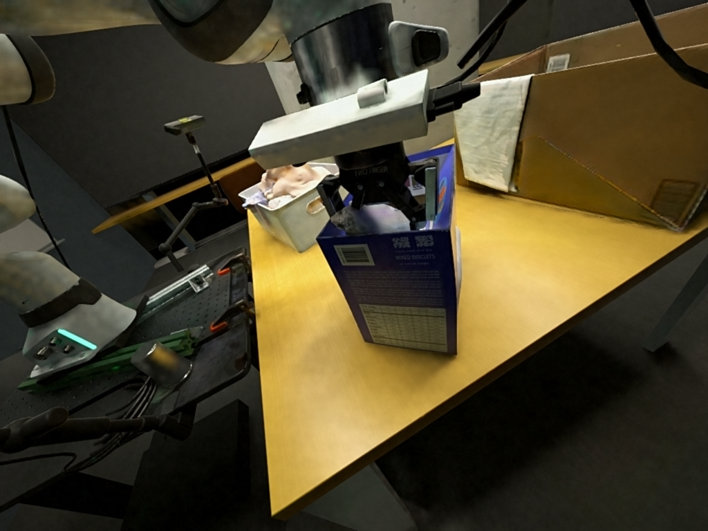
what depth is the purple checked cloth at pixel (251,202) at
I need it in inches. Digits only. 30.5
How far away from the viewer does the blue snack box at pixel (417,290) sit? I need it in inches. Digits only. 12.0
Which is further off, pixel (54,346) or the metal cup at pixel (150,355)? pixel (54,346)
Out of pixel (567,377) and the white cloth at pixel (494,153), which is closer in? white cloth at pixel (494,153)
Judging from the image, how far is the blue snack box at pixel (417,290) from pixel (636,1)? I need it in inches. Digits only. 9.9
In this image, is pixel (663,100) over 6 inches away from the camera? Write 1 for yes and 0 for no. 1
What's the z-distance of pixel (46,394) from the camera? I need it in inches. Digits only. 23.2
